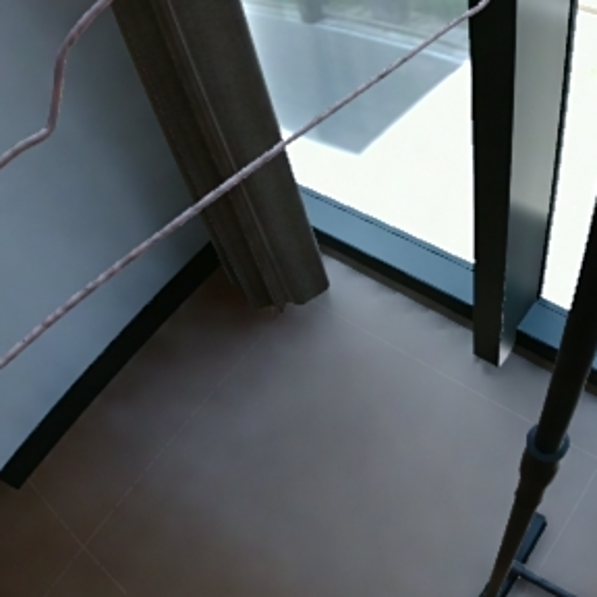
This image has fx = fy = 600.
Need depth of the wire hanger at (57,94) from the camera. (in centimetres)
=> 19.8 centimetres
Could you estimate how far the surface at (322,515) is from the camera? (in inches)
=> 42.6 inches
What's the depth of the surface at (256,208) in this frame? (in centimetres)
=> 113.0 centimetres
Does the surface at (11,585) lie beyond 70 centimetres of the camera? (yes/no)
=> Yes
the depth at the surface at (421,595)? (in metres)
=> 0.943 metres
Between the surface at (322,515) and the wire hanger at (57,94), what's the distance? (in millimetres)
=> 1015 millimetres
